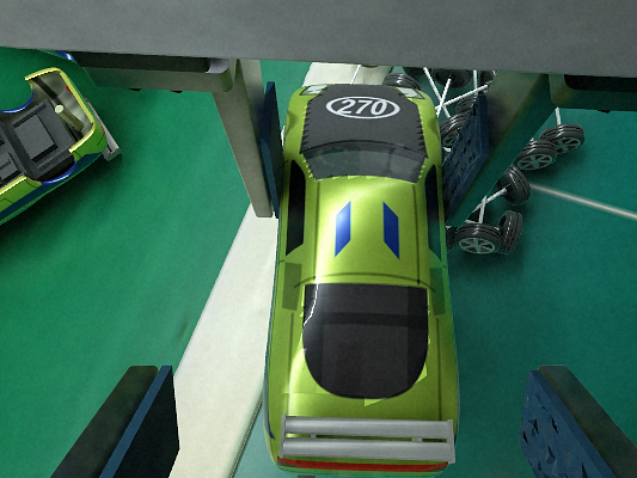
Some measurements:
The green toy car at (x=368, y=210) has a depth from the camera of fifteen centimetres.
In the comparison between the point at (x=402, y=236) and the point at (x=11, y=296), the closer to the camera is the point at (x=402, y=236).
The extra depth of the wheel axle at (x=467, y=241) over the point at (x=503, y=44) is seventeen centimetres.
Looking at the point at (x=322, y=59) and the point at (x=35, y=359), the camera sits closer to the point at (x=322, y=59).
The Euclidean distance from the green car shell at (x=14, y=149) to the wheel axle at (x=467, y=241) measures twenty-three centimetres.
